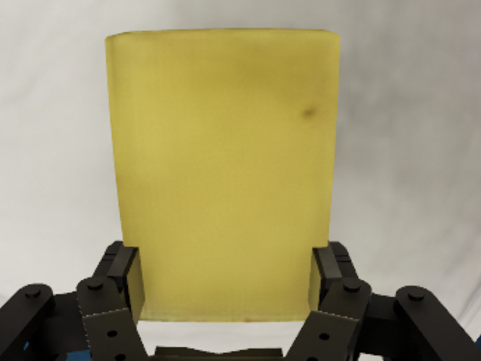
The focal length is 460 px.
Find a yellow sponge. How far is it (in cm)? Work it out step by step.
Location: (239, 187)
Edges: (116, 175), (333, 175)
Size in pixels = 333 - 116 = 217 px
True size ~ 6.9 cm
Depth = focal length * true size / size in pixels = 460 * 6.9 / 217 = 14.6 cm
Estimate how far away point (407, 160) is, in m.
0.214
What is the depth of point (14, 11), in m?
0.190
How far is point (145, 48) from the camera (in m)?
0.131
